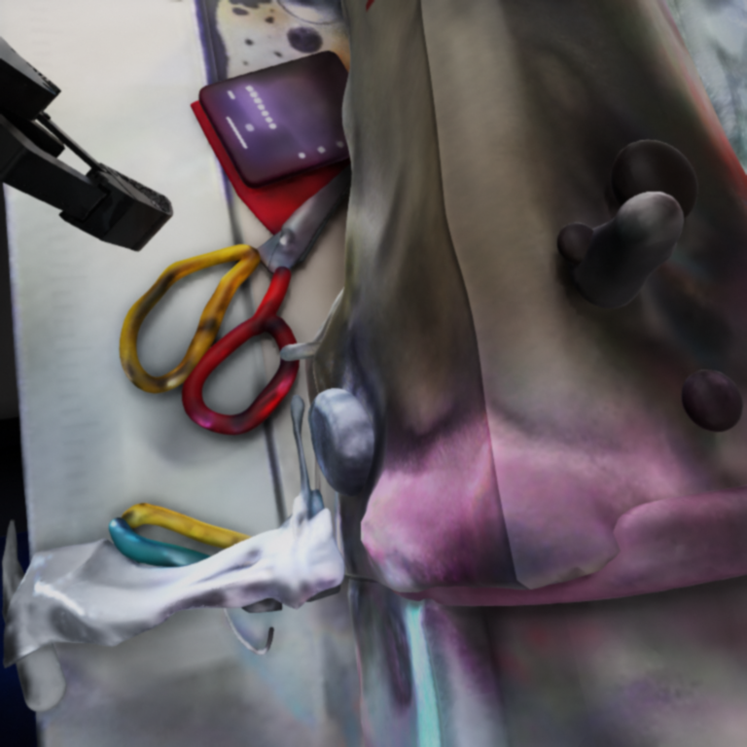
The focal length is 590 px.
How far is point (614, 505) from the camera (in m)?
0.165
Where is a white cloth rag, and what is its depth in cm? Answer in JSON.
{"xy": [50, 607], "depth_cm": 31.7}
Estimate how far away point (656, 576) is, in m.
0.158
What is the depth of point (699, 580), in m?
0.158
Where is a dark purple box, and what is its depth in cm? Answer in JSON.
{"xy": [283, 110], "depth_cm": 45.5}
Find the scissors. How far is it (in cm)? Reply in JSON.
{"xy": [196, 369], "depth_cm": 38.2}
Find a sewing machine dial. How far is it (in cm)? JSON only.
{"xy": [333, 411], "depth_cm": 26.6}
